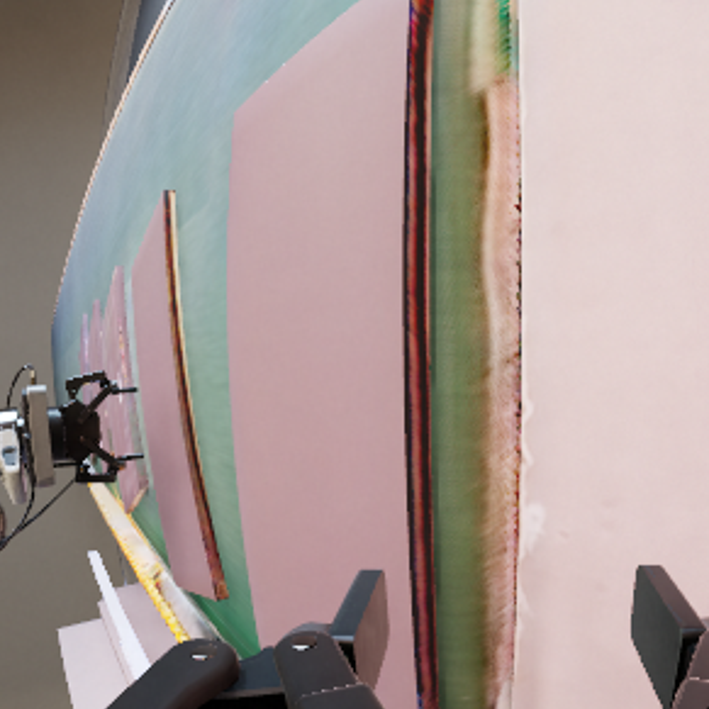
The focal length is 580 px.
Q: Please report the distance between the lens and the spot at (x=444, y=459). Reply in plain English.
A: Measured from the camera, the spot at (x=444, y=459) is 339 mm away.
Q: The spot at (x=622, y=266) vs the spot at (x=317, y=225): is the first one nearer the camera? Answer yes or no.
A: Yes.
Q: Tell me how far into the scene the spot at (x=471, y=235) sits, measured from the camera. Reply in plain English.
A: The spot at (x=471, y=235) has a depth from the camera of 333 mm.
